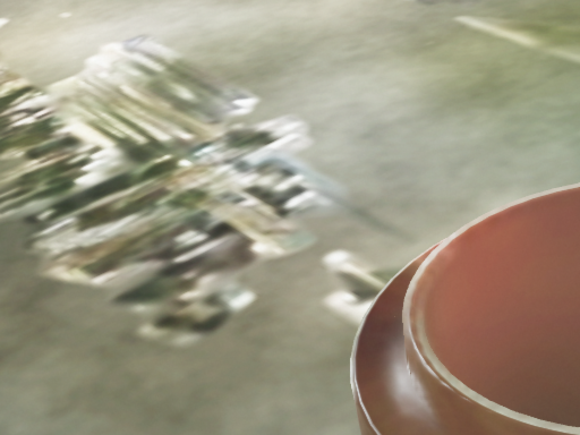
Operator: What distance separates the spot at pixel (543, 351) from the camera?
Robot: I'd say 395 millimeters.
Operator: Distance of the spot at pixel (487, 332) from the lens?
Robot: Its depth is about 380 millimeters.
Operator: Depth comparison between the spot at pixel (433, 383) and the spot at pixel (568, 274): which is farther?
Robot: The spot at pixel (568, 274) is more distant.
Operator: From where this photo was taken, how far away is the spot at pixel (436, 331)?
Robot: 354 millimeters, roughly.
